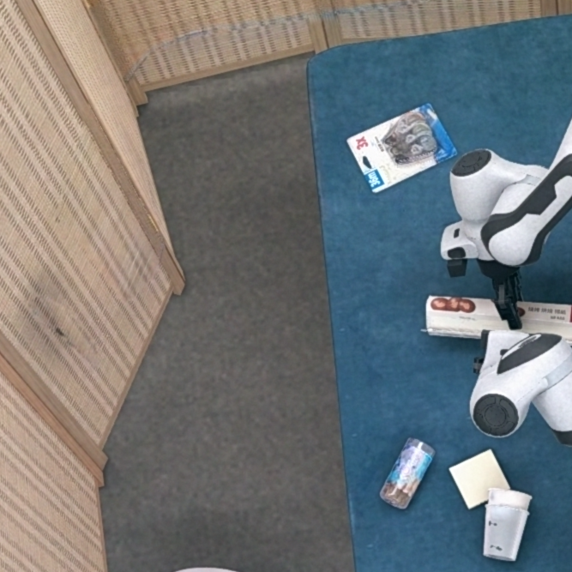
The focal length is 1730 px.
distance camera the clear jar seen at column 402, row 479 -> 2.92 m
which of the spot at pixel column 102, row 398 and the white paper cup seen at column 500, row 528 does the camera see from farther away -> the spot at pixel column 102, row 398
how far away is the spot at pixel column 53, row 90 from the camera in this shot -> 3.09 m
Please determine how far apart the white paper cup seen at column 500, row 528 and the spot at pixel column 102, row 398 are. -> 1.18 m
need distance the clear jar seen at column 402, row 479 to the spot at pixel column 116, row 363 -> 1.03 m
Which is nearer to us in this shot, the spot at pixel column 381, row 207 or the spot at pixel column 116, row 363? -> the spot at pixel column 381, row 207
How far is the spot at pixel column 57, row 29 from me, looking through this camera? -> 3.14 m
